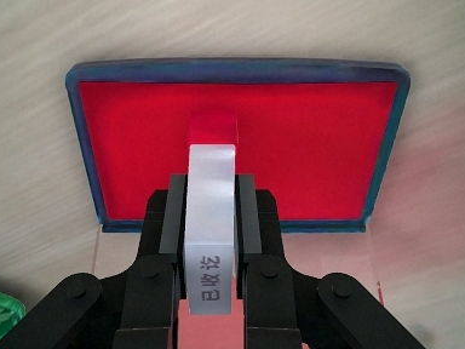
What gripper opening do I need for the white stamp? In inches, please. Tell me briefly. I'd put it at 0.5 inches.
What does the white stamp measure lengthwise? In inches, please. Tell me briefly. It's about 2.8 inches long.
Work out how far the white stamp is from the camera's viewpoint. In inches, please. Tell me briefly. Around 5.1 inches.
